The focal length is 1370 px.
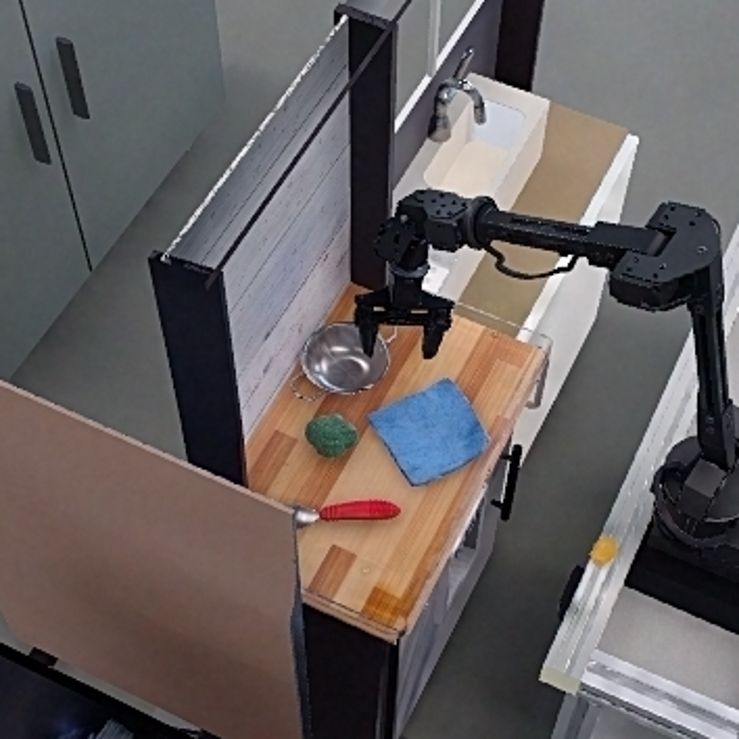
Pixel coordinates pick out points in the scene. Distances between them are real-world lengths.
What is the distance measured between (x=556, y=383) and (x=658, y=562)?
2.233 ft

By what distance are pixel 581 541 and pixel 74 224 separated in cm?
90.8

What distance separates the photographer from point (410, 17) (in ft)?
8.691

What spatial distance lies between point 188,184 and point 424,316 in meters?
1.100

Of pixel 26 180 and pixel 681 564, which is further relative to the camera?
pixel 26 180

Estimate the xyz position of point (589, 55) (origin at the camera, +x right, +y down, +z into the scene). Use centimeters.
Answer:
(41.4, -58.8, 259.4)

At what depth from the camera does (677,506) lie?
131.2cm

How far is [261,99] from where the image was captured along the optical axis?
252.1 cm

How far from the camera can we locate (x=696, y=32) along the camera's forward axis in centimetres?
263.3

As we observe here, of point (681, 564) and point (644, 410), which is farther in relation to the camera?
point (644, 410)

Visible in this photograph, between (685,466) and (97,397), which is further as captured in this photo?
(97,397)

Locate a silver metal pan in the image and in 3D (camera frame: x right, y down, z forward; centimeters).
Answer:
(328, 345), at (-4.6, -2.7, 154.8)

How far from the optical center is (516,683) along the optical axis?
6.152 ft

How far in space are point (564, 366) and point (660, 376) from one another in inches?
7.82

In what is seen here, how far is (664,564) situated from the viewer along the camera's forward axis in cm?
139.7

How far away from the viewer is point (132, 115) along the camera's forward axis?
2.166 meters

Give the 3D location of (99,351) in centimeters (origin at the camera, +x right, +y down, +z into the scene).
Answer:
(-43.1, -2.7, 219.5)

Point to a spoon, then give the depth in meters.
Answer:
(355,512), 1.419 meters

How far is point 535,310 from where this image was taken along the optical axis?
1691 mm

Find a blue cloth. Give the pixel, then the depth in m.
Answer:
(445, 441), 1.477 m
